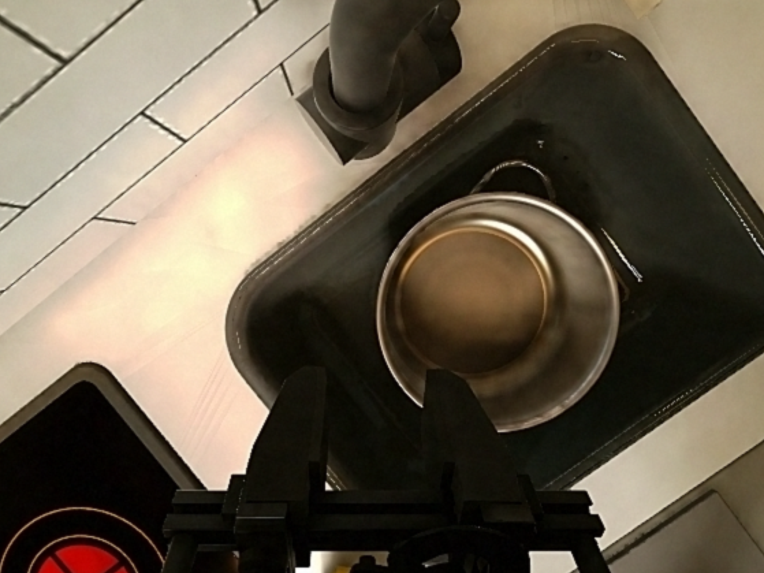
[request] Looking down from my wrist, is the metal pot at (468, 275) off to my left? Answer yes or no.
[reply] No
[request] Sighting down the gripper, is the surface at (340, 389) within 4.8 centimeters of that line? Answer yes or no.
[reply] No
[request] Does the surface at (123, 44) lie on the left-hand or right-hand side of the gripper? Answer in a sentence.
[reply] For alignment with the surface at (123, 44), the direction of travel is left.
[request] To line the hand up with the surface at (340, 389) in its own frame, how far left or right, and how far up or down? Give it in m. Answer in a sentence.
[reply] To line the gripper up with the surface at (340, 389) in its own frame, it should move 0.014 meters left and 0.092 meters down.
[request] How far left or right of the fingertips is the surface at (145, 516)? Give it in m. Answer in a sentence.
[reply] Seen from the wrist camera, the surface at (145, 516) is offset from the fingertips by 0.112 meters left.
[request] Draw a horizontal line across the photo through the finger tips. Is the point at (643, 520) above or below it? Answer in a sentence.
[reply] The point at (643, 520) appears below the finger tips in the photo.
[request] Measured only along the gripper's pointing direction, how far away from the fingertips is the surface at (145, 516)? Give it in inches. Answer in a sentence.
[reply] Counting only the direction the gripper points, the surface at (145, 516) is ahead of the jaw tips by 1.3 inches.
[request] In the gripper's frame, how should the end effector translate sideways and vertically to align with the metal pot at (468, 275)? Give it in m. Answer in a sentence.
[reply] The alignment correction needed for the metal pot at (468, 275) in the gripper frame is 0.064 meters right and 0.033 meters down.
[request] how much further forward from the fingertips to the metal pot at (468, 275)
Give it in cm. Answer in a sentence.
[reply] The metal pot at (468, 275) lies ahead of the gripper tips, along the gripper axis, by 13.7 centimeters.
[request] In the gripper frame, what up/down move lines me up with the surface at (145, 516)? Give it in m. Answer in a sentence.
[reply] The TCP, moving up or down in the gripper's frame to center on the surface at (145, 516), needs to go 0.115 meters down.
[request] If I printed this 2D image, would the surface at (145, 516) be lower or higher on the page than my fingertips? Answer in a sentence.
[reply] In the 2D image, the surface at (145, 516) appears lower than the fingertips.
